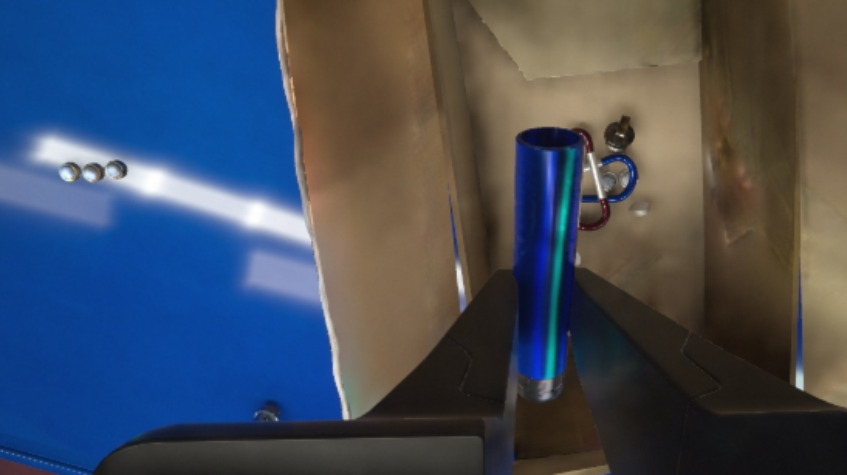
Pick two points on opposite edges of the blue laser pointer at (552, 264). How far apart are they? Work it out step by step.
True span ≈ 1.3 cm
Edges: (512, 262), (576, 266)
Span in pixels = √((576 - 512)² + (266 - 262)²) = 64 px
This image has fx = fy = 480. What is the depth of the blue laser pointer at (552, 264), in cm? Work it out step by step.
Distance from the camera = focal length × true span / span in pixels = 480 × 1.3 / 64 = 9.8 cm
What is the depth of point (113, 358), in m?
0.249
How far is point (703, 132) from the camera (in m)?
0.207
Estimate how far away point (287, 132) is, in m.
0.219
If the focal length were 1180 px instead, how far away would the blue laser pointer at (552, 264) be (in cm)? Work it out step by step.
Distance from the camera = focal length × true span / span in pixels = 1180 × 1.3 / 64 = 24.0 cm
